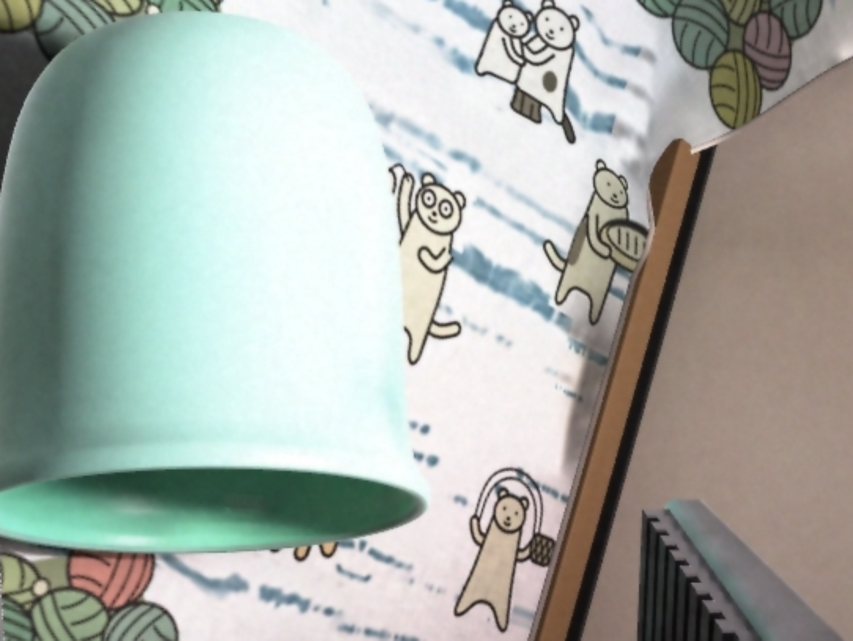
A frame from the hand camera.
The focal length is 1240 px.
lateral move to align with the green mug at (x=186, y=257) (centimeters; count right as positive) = -2.4
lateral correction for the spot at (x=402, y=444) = right
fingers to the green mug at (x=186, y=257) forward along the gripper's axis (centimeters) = 5.5
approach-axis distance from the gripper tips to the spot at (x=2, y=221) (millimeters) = 80
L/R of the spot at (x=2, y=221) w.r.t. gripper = left
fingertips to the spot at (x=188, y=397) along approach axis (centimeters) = 4.3
